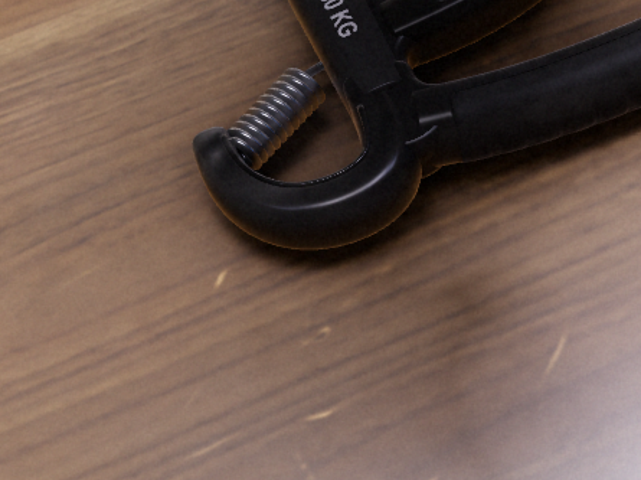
### What's the distance from my viewpoint to the black grip strengthener at 555,104?
Its depth is about 16.2 inches.

### How far is the black grip strengthener at 555,104 located from point 316,303?
Somewhere around 3.4 inches.

### From this vantage point, how far off is point 222,420?
Maybe 15.7 inches.

### Point 533,19 to point 185,114, how far?
Around 4.3 inches, point to point.

### How far is point 185,114 from where the picture was taken?
Approximately 17.9 inches.

### What's the depth of point 192,100 in this frame?
About 18.0 inches from the camera.

### Point 359,245 — depth?
It's about 16.6 inches away.

### Tell me the distance from the viewpoint to point 316,303.
Point 316,303 sits about 16.3 inches away.

